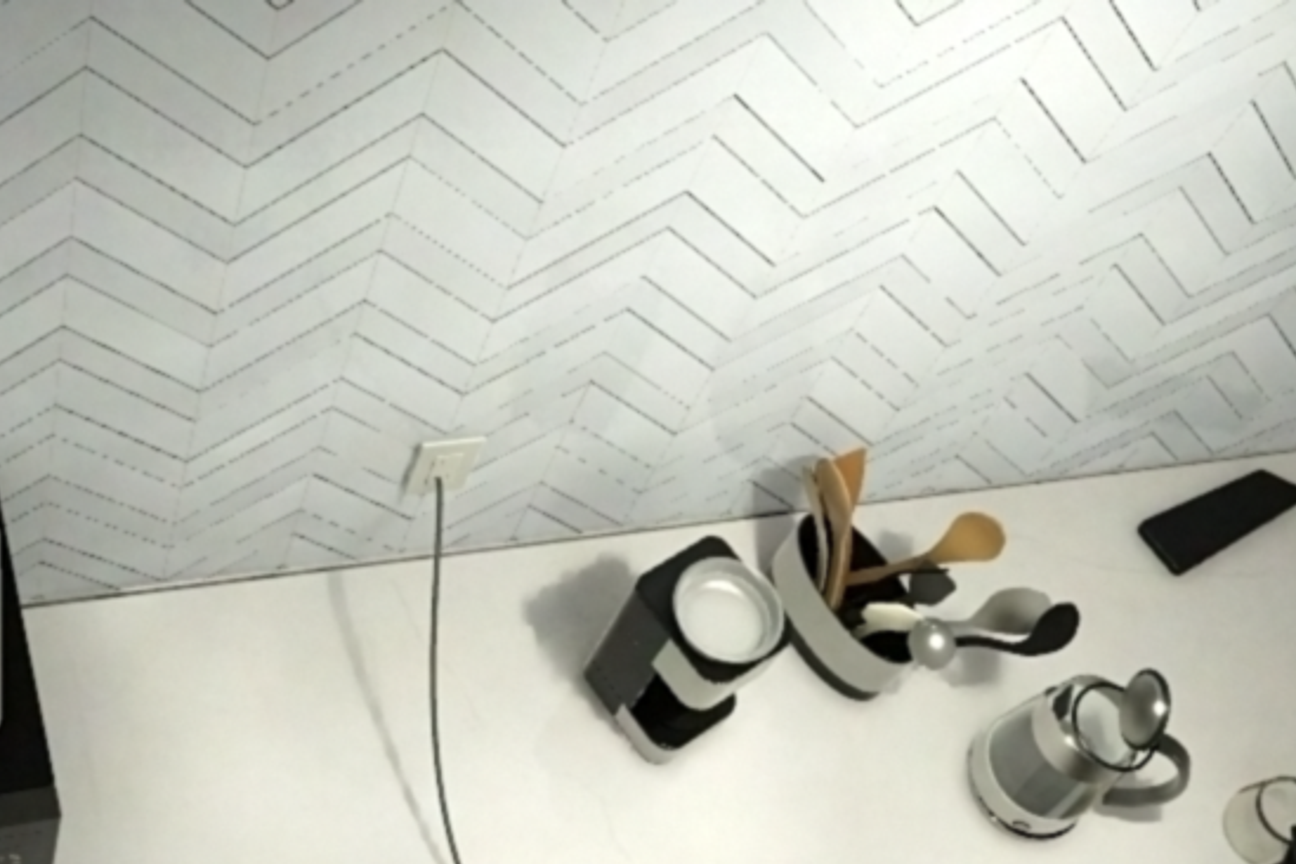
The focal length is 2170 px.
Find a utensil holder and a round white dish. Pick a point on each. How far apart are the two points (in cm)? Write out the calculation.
Utensil holder: at (853, 584), depth ≈ 274.9 cm
Round white dish: at (714, 603), depth ≈ 247.5 cm
Gap in the image plane ≈ 20.8 cm
Depth gap = 274.9 - 247.5 = 27.4 cm
Straight-line distance = √(gap in the image plane² + depth gap²) = √(20.8² + 27.4²) = 34.4 cm
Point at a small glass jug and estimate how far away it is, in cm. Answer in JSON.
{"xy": [1254, 813], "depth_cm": 272.1}
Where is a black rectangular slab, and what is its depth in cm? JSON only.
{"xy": [1186, 541], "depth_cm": 296.1}
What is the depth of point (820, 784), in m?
2.690
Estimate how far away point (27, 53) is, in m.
1.699
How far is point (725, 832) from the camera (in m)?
2.633
